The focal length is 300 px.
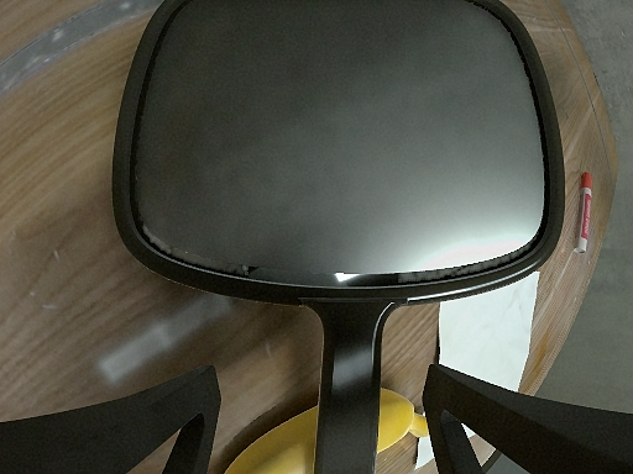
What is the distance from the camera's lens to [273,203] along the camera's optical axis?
99mm

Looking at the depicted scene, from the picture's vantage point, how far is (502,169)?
3.89 inches

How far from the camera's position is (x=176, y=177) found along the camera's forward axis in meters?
0.10

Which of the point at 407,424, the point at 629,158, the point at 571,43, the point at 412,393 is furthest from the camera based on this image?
the point at 629,158

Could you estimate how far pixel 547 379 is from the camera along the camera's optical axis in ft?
3.74

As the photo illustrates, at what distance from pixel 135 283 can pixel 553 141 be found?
0.606 ft

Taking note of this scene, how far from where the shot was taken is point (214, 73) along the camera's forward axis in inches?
3.94

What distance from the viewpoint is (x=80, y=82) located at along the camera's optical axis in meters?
0.09

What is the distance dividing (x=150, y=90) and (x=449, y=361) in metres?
0.23

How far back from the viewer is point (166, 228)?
0.324 feet

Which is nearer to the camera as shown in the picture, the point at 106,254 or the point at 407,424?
the point at 106,254

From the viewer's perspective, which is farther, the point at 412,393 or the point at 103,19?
the point at 412,393

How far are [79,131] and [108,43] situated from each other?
0.04m

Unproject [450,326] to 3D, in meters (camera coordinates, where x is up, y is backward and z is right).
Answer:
(-0.059, -0.178, 0.088)

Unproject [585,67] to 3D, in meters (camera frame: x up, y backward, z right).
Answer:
(0.397, -0.421, 0.628)

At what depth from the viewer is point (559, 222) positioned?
94 millimetres

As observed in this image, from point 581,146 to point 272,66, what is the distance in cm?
49.2
